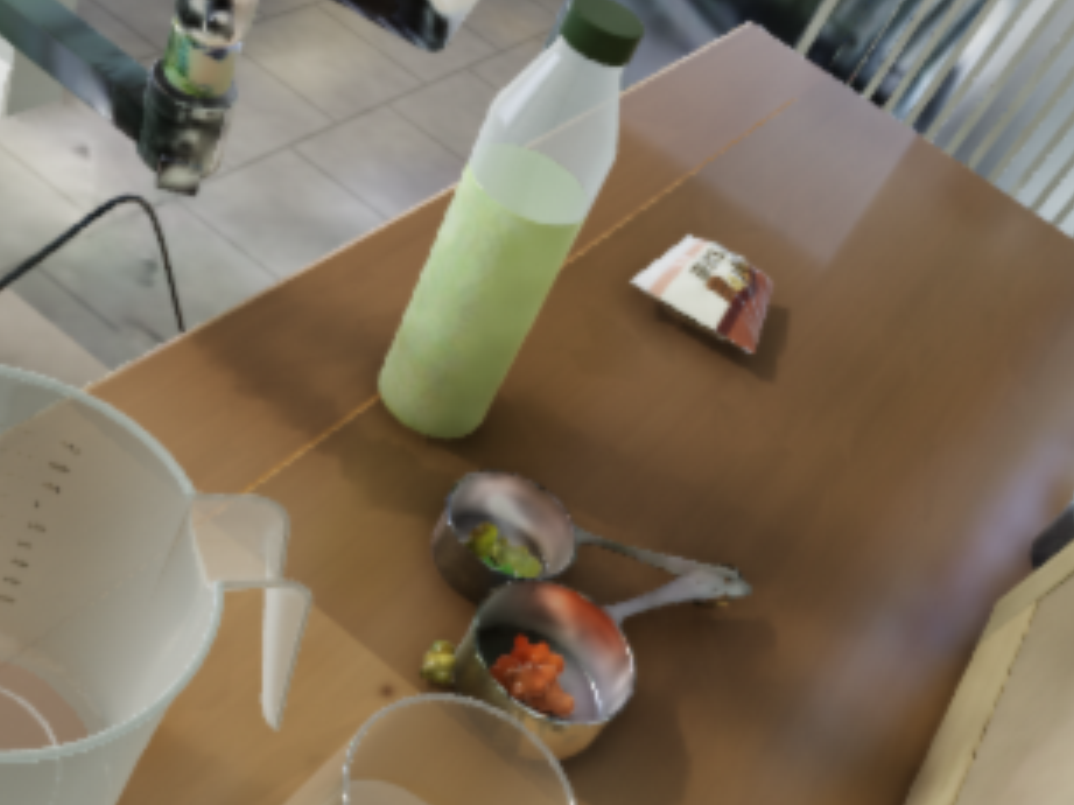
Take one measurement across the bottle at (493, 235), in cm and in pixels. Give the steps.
Actual size ≈ 5.3 cm
Opposite edges: (448, 212), (559, 268)
Apparent size = √((559 − 448)² + (268 − 212)²) = 124 px
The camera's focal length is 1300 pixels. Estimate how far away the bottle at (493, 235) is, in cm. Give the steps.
Depth = focal length × actual size / apparent size = 1300 × 5.3 / 124 = 55.6 cm
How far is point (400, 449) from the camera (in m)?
0.61
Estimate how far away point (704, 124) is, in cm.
95.6
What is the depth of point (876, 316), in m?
0.86
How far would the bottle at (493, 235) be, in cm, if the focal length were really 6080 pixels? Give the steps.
Depth = focal length × actual size / apparent size = 6080 × 5.3 / 124 = 259.9 cm
